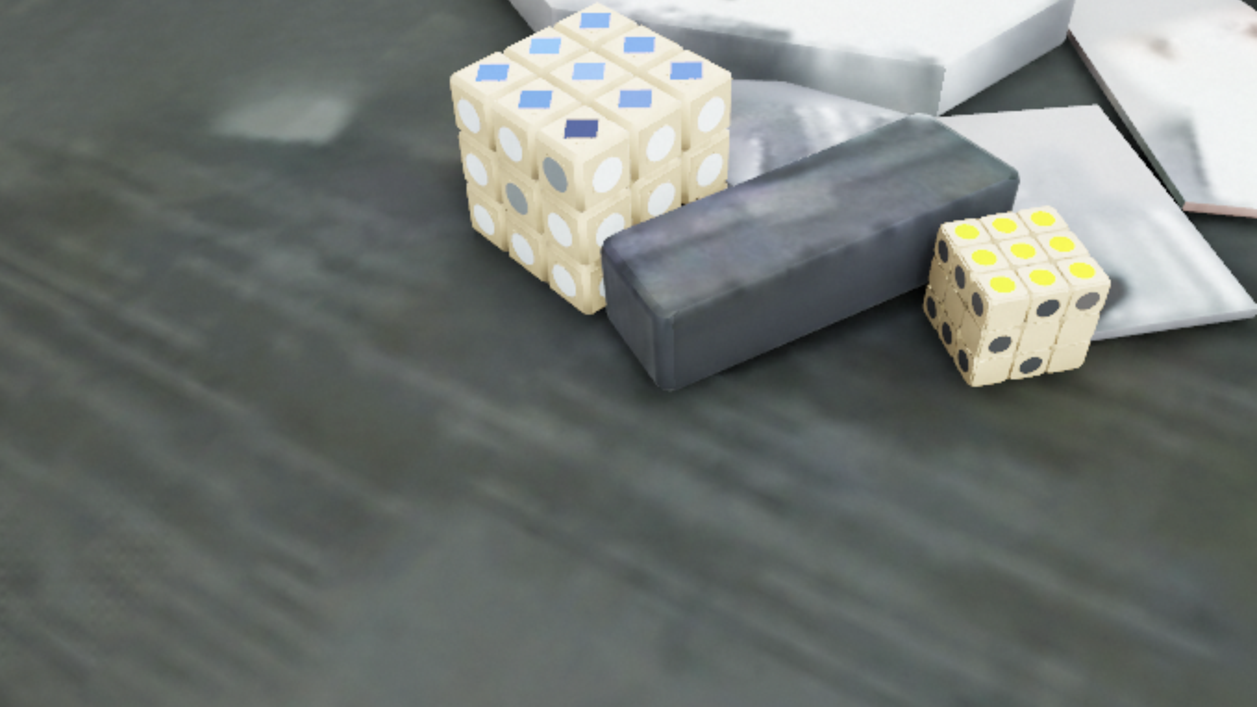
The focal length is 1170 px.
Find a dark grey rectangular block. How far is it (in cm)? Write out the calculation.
Location: (859, 252)
Opposite edges: (612, 325), (1001, 160)
Size in the image = √((1001 − 612)² + (325 − 160)²) = 423 px
Physical size ≈ 11.7 cm
Depth = focal length × physical size / size in the image = 1170 × 11.7 / 423 = 32.4 cm
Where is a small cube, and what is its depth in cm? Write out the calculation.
Location: (987, 302)
Opposite edges: (924, 311), (1108, 279)
Size in the image = √((1108 − 924)² + (311 − 279)²) = 187 px
Physical size ≈ 5.0 cm
Depth = focal length × physical size / size in the image = 1170 × 5.0 / 187 = 31.3 cm
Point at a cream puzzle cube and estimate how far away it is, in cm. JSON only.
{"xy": [567, 136], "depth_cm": 30.6}
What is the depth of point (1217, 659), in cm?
25.0
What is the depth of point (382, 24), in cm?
46.8
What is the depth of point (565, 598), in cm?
27.3
